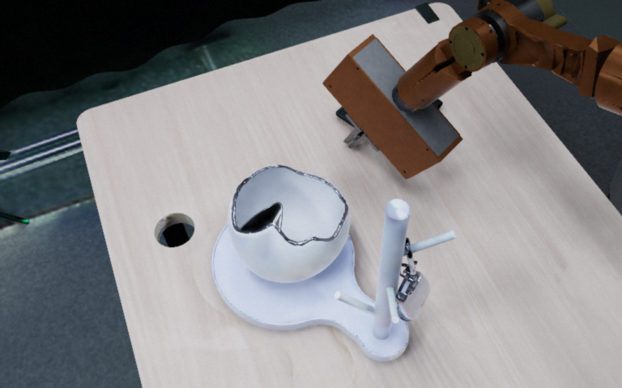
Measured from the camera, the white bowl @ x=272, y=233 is 66.1 cm away.
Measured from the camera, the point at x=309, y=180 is 76.4 cm away.
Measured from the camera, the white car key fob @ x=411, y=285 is 59.4 cm away.
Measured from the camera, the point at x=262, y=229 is 66.4 cm away.
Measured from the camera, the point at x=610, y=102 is 51.0 cm away.
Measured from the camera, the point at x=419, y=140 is 71.4 cm away.
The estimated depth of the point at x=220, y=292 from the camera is 73.7 cm.
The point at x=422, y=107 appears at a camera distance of 68.9 cm.
